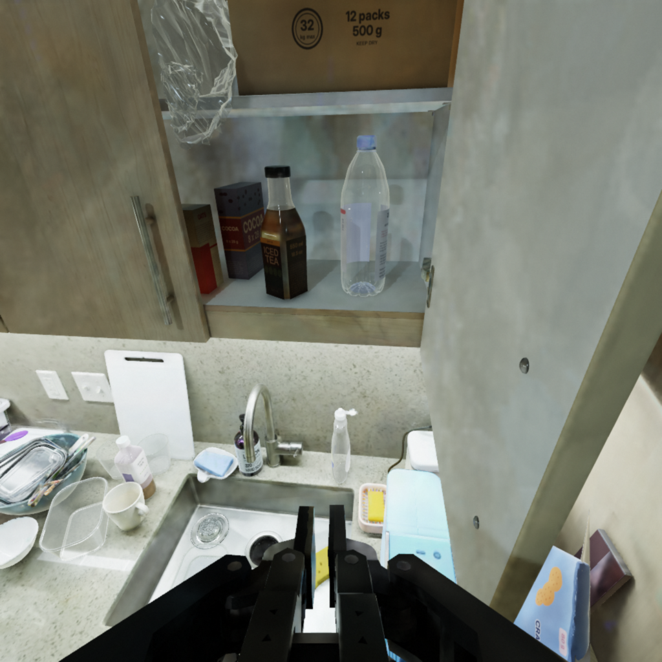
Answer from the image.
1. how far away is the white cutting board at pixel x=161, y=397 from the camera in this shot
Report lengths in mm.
Approximately 1080mm.
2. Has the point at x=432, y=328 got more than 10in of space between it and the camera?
Yes.
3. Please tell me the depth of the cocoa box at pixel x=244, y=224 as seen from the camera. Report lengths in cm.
Approximately 67.7cm.
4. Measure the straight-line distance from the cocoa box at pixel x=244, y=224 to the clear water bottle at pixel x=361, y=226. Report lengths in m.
Approximately 0.248m.
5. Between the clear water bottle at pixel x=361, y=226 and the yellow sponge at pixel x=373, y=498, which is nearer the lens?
The clear water bottle.
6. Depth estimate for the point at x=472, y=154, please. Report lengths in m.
Approximately 0.308m.
